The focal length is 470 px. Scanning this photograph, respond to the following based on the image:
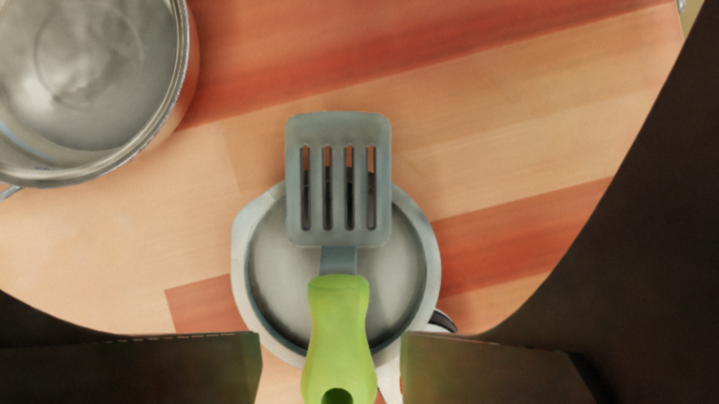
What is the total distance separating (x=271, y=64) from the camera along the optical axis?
18.0cm

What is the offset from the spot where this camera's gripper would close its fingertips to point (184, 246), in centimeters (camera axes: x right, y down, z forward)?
(-6.1, -1.9, 6.8)

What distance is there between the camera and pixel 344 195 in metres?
0.146

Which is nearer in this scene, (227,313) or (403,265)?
(403,265)

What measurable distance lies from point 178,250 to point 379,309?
0.275 ft

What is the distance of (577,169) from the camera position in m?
0.182

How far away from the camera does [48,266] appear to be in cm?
18.6

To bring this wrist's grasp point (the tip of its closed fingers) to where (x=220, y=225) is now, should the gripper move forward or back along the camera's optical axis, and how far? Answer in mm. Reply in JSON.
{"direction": "forward", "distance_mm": 67}

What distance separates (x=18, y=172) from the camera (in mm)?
155

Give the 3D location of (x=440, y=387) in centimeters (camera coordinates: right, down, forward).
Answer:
(1.2, 2.7, 6.8)

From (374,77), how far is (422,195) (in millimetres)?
49

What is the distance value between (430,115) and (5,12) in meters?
0.166

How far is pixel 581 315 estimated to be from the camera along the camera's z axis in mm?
30

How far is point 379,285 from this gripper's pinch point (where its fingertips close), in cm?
4.4

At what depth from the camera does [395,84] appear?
0.181 m

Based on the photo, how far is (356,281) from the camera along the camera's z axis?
0.135 meters

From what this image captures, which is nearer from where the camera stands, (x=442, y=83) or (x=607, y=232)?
(x=607, y=232)

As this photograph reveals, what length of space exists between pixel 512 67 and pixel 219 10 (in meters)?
0.113

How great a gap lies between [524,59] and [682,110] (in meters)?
0.173

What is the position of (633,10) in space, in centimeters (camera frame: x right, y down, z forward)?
(10.3, -7.2, 17.8)

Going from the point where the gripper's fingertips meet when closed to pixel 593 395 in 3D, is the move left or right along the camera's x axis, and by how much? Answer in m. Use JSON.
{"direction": "right", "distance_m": 0.021}

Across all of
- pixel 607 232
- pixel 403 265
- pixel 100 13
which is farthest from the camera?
pixel 100 13

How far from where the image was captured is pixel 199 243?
7.28 inches

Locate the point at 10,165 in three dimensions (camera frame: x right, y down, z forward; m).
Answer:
(-0.115, -0.012, 0.156)

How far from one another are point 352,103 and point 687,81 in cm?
16.5

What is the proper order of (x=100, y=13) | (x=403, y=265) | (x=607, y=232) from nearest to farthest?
(x=607, y=232) → (x=403, y=265) → (x=100, y=13)
